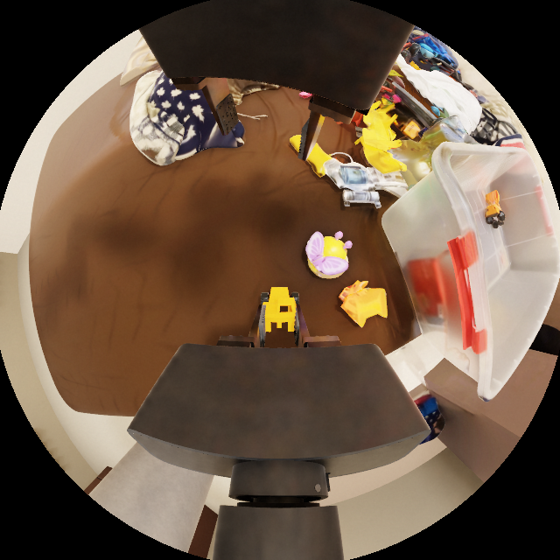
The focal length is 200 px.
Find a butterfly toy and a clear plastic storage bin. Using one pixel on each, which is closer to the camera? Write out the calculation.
Butterfly toy: pixel (330, 251), depth: about 24.2 cm
Clear plastic storage bin: pixel (467, 318), depth: about 12.8 cm
Depths: 12.8 < 24.2
Closer to the camera: clear plastic storage bin
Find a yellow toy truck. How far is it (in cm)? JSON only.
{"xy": [272, 307], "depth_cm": 19.6}
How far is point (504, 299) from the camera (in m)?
0.218
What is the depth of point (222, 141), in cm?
27.1
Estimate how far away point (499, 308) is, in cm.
21.5
